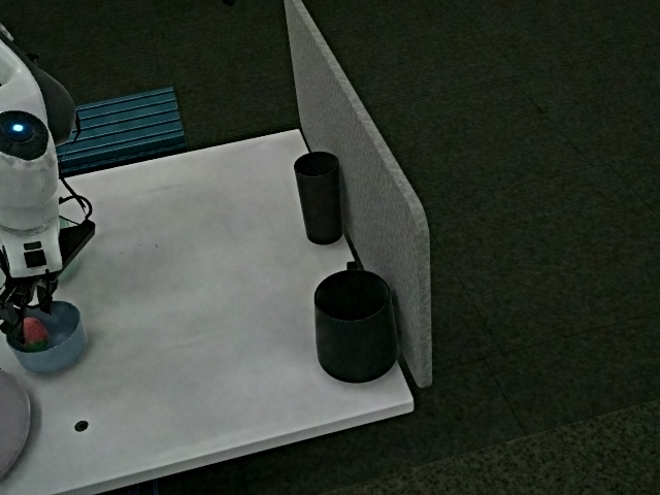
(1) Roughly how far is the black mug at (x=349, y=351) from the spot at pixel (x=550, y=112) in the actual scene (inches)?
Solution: 73.6
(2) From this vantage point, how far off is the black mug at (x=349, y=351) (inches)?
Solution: 44.5
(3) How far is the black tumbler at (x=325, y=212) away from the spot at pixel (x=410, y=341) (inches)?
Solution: 12.9
